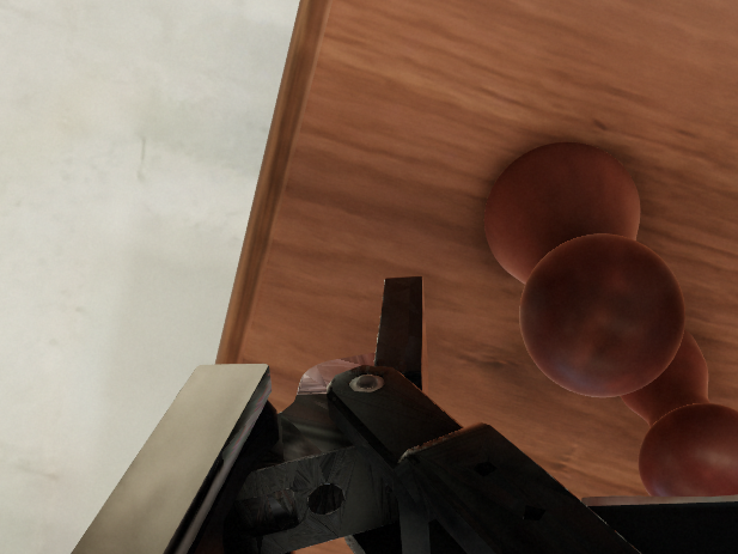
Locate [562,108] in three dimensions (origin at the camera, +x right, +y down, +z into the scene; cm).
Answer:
(4.7, -4.0, 20.6)

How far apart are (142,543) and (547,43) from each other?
0.505 ft

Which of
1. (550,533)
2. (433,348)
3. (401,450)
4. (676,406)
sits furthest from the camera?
(433,348)

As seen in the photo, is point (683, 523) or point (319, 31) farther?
point (319, 31)

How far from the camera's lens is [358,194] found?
0.218 m

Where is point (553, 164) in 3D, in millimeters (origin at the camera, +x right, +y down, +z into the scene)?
(43, -26, 200)

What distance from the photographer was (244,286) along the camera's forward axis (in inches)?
9.24

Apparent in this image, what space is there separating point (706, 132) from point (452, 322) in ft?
0.261

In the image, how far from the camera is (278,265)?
8.93 inches

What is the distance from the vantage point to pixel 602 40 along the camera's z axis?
0.199m

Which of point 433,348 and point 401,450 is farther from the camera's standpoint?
point 433,348

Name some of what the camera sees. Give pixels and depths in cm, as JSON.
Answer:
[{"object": "dark red large pawn", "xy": [568, 229], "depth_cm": 18.1}]

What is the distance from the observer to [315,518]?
4.64 inches

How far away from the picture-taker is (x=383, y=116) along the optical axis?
210 millimetres

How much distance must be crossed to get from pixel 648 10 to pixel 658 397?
90 mm

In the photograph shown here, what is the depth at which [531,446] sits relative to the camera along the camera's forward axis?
244mm

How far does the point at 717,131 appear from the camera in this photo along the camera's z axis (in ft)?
0.672
